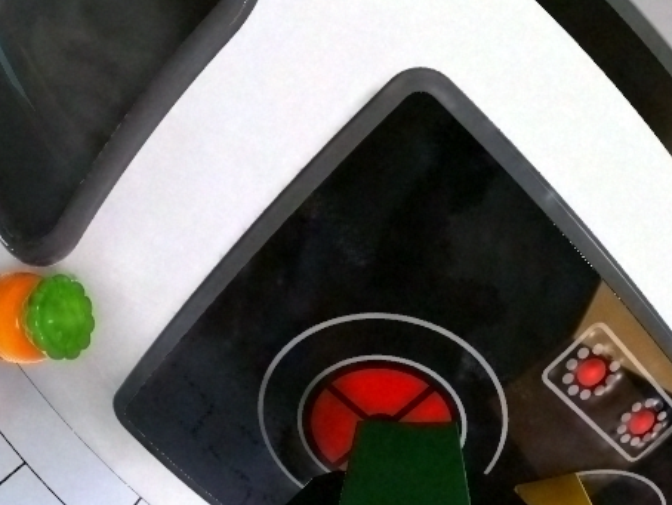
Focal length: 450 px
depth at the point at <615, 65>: 577 mm.
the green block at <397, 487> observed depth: 83 mm.
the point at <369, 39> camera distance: 130 mm.
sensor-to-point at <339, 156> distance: 135 mm.
